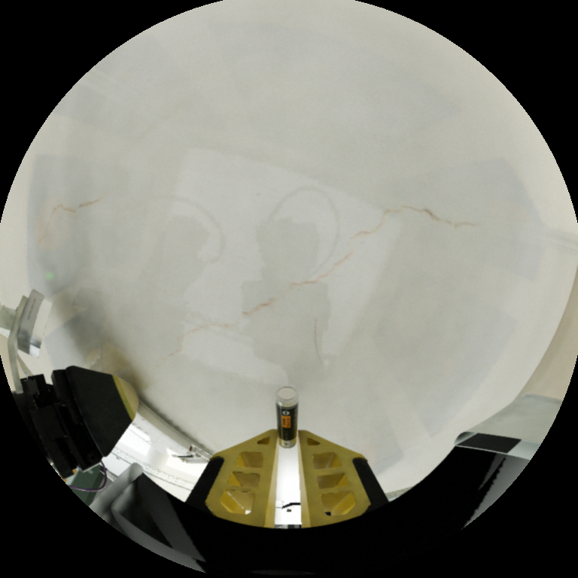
The camera depth at the spot at pixel x=353, y=86 is 63 mm.
The depth of the spot at pixel x=415, y=312 is 103 mm.
In camera coordinates, the spot at pixel x=104, y=188 has a depth of 76 mm.
From where the picture was taken, the spot at pixel x=326, y=459 is about 68 mm away.
Out of the spot at pixel x=439, y=399 and the spot at pixel x=433, y=151, closest to the camera is the spot at pixel x=433, y=151.
The camera depth at the spot at pixel x=354, y=216 is 86 mm.
